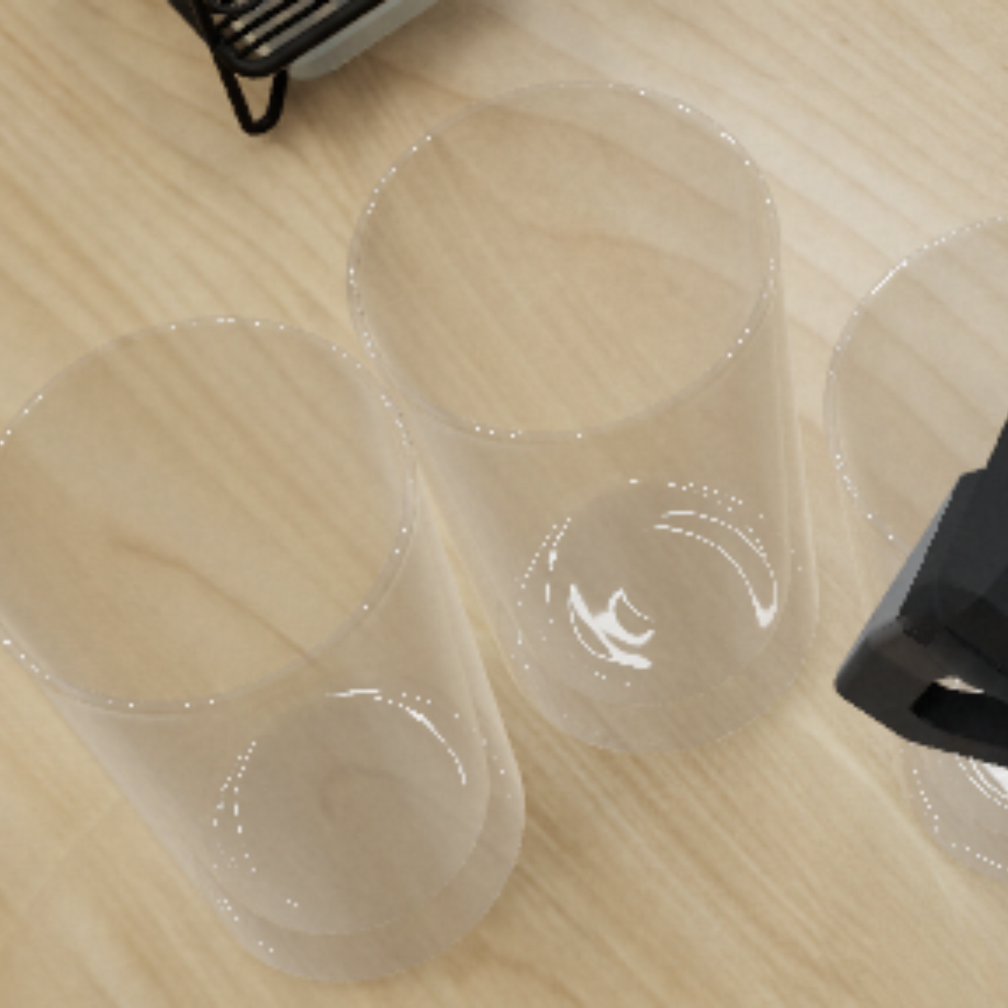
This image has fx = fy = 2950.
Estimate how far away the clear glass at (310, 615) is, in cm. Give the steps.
Actual size: about 6.0 cm
Edges: (105, 776), (433, 519)
Apparent size = sqrt((433 - 105)^2 + (776 - 519)^2) = 417 px
Distance = focal length * actual size / apparent size = 2950 * 6.0 / 417 = 42.4 cm
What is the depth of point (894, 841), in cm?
48.7
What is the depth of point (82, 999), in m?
0.483
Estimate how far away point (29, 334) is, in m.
0.550
